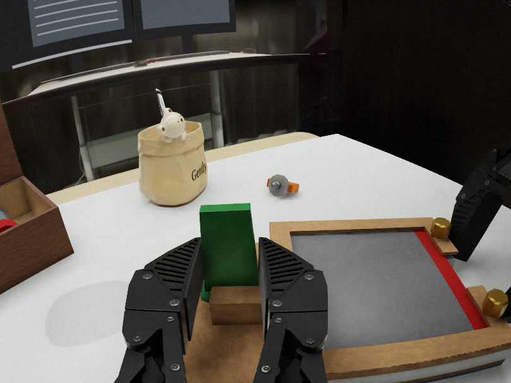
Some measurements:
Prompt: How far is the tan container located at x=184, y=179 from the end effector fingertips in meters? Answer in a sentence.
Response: Measured from the fingertips, the tan container is 0.162 m away.

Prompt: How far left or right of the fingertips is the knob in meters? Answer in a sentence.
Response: With respect to the gripper tips, the lateral displacement of the knob is 0.048 m to the right.

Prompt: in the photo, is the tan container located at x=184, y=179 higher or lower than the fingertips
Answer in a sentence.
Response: The tan container located at x=184, y=179 is higher in the photo.

